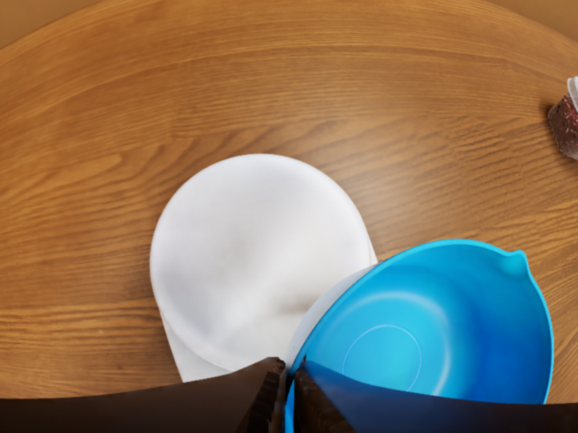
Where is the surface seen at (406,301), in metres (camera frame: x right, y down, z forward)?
(0.046, 0.033, 0.104)

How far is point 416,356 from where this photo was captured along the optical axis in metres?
0.100

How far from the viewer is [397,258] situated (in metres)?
0.060

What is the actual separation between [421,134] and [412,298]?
196 millimetres

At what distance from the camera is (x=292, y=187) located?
184mm

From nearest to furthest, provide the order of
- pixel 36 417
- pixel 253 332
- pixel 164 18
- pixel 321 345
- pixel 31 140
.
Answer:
pixel 36 417
pixel 321 345
pixel 253 332
pixel 31 140
pixel 164 18

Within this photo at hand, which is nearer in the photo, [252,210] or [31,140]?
[252,210]

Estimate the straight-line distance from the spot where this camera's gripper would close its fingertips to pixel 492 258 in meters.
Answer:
0.066

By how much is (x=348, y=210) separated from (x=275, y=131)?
0.096 meters

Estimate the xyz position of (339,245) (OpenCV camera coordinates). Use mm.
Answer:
(31, 18, 179)

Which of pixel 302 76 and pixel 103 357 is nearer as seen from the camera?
pixel 103 357

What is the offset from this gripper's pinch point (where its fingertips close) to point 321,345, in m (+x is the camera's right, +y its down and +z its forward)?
(0.012, 0.001, 0.027)

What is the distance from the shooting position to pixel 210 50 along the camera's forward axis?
0.813 ft

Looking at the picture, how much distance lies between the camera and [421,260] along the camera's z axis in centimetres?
8.5

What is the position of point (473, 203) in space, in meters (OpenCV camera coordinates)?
(0.174, -0.012, 0.239)

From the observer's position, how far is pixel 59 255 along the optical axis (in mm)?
194

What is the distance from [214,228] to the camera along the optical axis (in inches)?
6.86

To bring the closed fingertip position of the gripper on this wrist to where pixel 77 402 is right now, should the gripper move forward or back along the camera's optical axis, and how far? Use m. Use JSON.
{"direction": "back", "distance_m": 0.056}

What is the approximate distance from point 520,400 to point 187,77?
1.025ft

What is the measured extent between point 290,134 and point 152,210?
12.7cm

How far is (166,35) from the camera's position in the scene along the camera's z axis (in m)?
0.249

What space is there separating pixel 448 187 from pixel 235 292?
0.205m

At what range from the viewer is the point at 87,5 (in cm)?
25.6

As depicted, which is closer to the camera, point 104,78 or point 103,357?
point 103,357

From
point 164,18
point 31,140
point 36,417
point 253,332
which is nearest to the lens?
point 36,417

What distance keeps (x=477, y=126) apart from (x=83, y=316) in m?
0.418

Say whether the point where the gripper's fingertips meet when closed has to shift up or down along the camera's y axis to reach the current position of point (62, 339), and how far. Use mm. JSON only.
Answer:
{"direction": "down", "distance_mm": 58}
